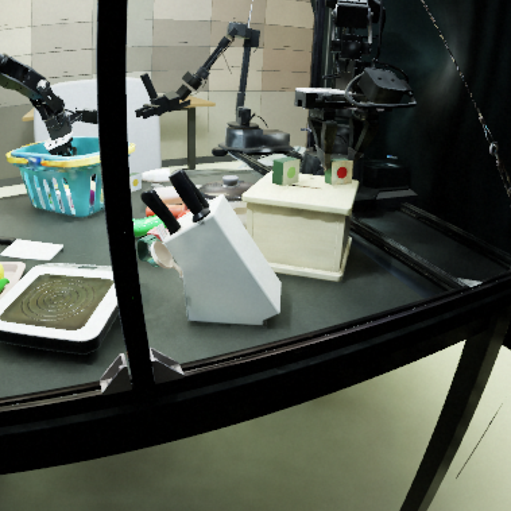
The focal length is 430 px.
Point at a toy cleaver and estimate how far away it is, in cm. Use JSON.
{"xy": [28, 250], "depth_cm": 60.4}
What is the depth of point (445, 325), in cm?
52.8
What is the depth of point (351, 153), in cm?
64.2
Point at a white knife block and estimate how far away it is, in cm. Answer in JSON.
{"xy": [209, 262], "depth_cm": 44.7}
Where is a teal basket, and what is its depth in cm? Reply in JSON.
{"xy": [37, 163], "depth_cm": 69.2}
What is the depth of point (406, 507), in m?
0.897
